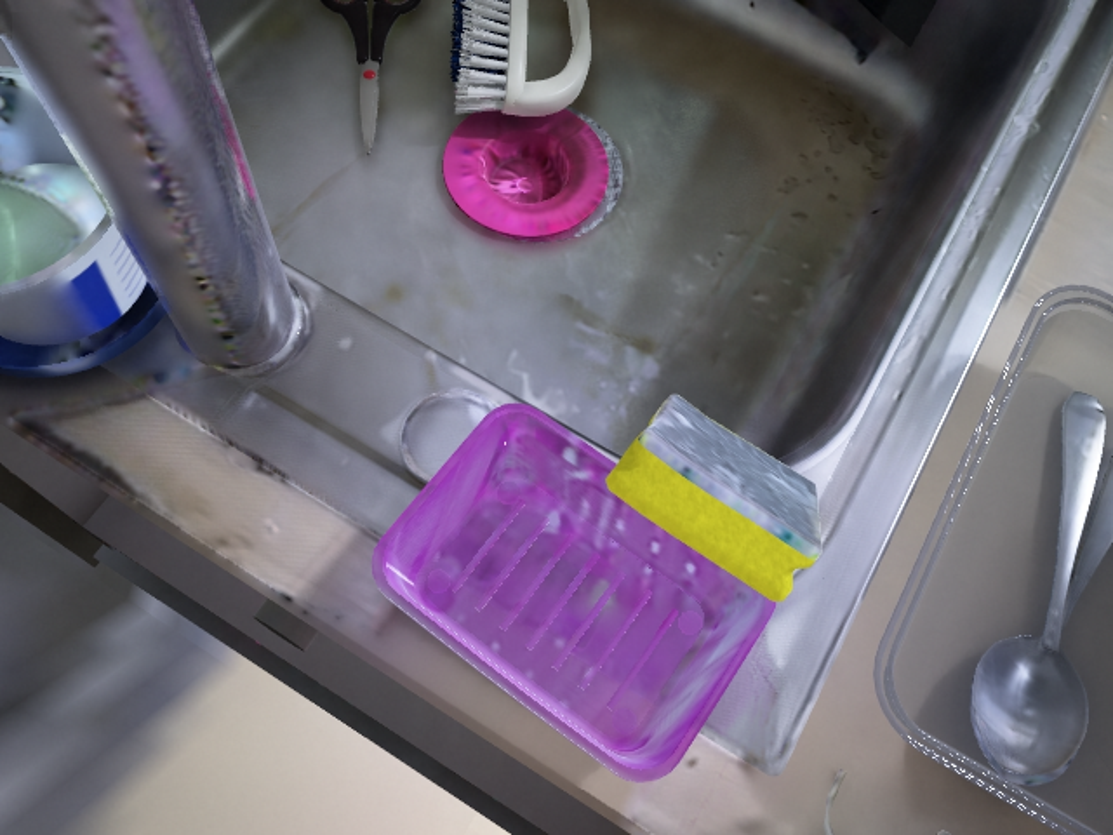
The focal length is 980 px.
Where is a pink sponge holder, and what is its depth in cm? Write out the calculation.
Pixel: (623, 601)
Opposite edges: (433, 477), (716, 702)
Apparent span = √((716 − 433)² + (702 − 477)²) = 362 px
Physical span ≈ 12.4 cm
Distance from the camera = focal length × physical span ÷ apparent span = 980 × 12.4 ÷ 362 = 33.6 cm
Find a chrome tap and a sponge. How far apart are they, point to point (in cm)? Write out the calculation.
Chrome tap: pixel (202, 260), depth ≈ 32.3 cm
Sponge: pixel (713, 501), depth ≈ 31.0 cm
Gap in the image plane ≈ 18.5 cm
Depth gap = 32.3 − 31.0 = 1.3 cm
Straight-line distance = √(gap in the image plane² + depth gap²) = √(18.5² + 1.3²) = 18.5 cm
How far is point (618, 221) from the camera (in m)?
0.64
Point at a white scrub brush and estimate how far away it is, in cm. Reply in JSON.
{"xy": [498, 80], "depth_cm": 61.5}
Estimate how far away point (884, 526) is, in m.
0.40
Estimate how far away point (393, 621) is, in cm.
36.7
